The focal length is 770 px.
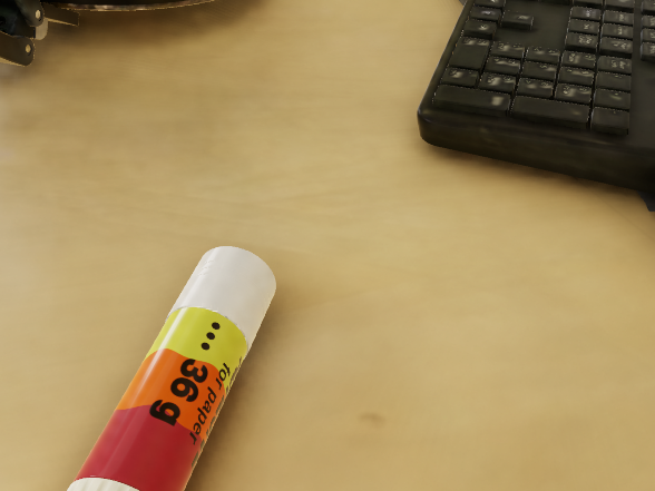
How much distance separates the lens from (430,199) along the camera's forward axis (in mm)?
350

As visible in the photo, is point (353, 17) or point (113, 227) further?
point (353, 17)

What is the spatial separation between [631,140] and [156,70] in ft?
0.810

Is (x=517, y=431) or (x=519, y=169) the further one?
(x=519, y=169)

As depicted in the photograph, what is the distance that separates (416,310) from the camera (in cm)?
29.6

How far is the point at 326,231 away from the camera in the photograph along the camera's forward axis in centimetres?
33.0

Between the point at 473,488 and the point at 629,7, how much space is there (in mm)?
336

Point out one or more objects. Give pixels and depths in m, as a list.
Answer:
- glue stick [162,441]: 0.216 m
- black keyboard [566,90]: 0.377 m

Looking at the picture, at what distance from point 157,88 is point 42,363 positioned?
0.186 metres

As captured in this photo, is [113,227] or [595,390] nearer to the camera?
[595,390]

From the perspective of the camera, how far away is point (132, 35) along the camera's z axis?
45.5 centimetres

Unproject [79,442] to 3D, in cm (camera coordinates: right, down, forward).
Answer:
(-7.7, 6.2, 24.7)

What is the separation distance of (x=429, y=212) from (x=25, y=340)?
0.561ft

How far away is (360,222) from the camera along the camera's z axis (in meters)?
0.336

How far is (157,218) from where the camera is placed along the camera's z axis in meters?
0.332

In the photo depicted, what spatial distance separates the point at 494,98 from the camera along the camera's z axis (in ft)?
1.219

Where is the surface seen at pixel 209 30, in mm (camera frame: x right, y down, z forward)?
(-67, -125, 465)

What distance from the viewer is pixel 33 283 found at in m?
0.300
